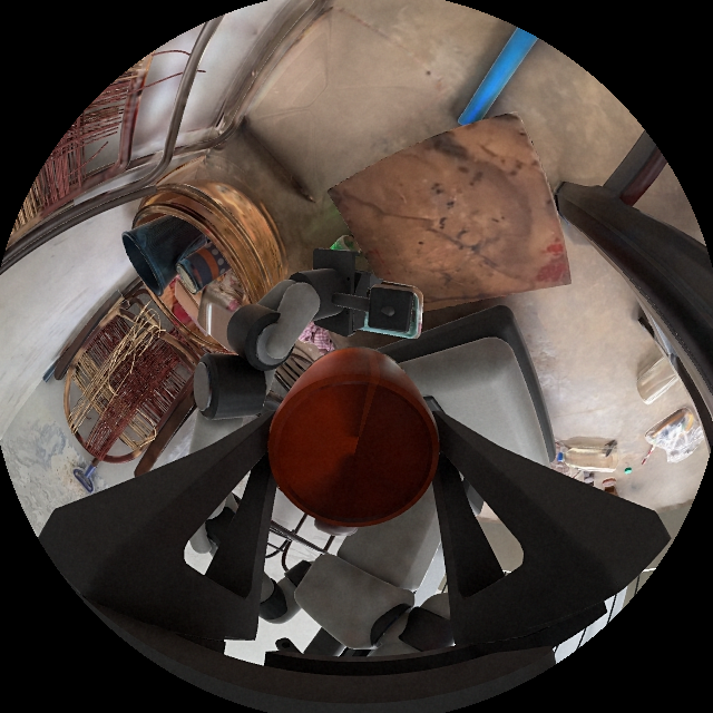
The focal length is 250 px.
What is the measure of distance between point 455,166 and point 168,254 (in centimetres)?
59.2

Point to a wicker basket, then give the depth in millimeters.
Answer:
(225,237), 416 millimeters

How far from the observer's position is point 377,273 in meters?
0.446

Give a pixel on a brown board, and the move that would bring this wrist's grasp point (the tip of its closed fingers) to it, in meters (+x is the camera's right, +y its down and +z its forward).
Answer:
[475,214], offset (0.170, -0.227, 0.207)

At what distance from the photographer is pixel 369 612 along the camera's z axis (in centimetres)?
23.0

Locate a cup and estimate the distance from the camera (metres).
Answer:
(374,461), 0.067 metres

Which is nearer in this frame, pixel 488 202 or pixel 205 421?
pixel 205 421

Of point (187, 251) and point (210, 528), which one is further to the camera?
point (187, 251)

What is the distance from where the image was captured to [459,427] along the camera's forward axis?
0.066 metres

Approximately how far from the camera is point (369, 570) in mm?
319

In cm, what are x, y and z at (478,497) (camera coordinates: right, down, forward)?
(28.5, 32.9, 48.0)

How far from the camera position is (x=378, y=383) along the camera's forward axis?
65 millimetres

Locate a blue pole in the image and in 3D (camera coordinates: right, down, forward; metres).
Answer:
[482,100], at (0.176, -0.357, 0.189)

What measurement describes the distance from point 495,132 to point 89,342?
47.24 inches

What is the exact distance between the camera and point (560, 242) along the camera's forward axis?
25.0 cm

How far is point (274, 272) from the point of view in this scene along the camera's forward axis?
54.8 cm

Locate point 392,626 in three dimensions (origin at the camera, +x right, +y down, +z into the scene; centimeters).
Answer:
(5.2, 38.9, 21.1)

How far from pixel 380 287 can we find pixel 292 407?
187 millimetres

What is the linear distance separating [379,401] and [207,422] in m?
0.222

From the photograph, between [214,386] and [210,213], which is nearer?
[214,386]

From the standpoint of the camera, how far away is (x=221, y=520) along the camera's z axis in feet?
0.952
